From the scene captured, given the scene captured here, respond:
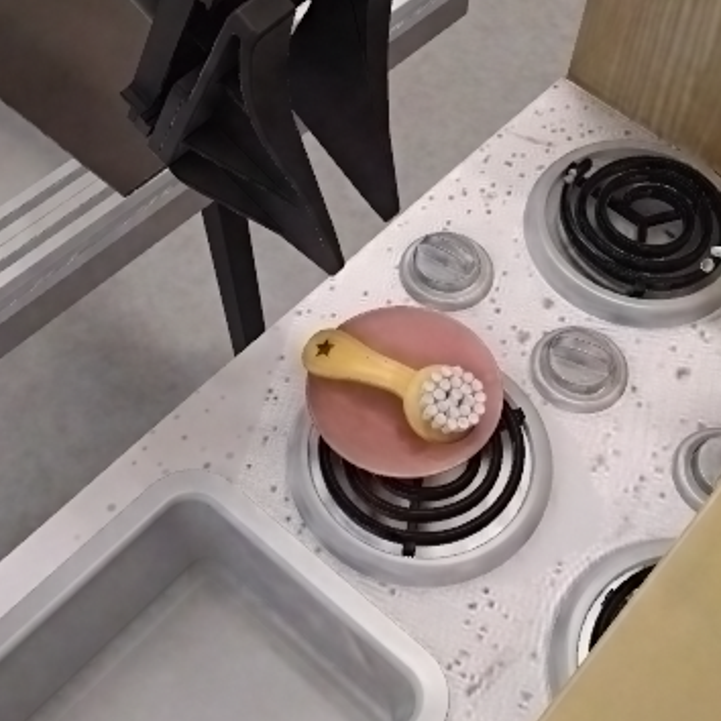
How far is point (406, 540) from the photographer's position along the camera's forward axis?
0.40 m

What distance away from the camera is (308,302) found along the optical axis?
0.49 m

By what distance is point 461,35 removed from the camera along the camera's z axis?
154.0cm

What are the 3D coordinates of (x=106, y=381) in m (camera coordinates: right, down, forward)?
(-0.333, 0.032, 1.170)

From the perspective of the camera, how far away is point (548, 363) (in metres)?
0.46

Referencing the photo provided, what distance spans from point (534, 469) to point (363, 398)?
9.3cm

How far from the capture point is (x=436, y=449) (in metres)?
0.42

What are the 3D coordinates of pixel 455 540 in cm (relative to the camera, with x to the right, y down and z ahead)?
(4.5, 8.6, 40.4)

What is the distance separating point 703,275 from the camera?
487 mm

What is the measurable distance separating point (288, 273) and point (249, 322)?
0.634 feet

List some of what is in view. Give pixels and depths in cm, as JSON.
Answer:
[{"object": "yellow brush", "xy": [451, 400], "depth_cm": 40.7}, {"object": "stove knob", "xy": [451, 251], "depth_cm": 48.8}]

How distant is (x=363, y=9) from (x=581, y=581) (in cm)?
26.3

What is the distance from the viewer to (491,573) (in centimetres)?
41.0

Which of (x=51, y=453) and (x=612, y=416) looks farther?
(x=51, y=453)

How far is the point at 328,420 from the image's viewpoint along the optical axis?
424 millimetres

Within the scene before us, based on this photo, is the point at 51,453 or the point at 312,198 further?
the point at 51,453
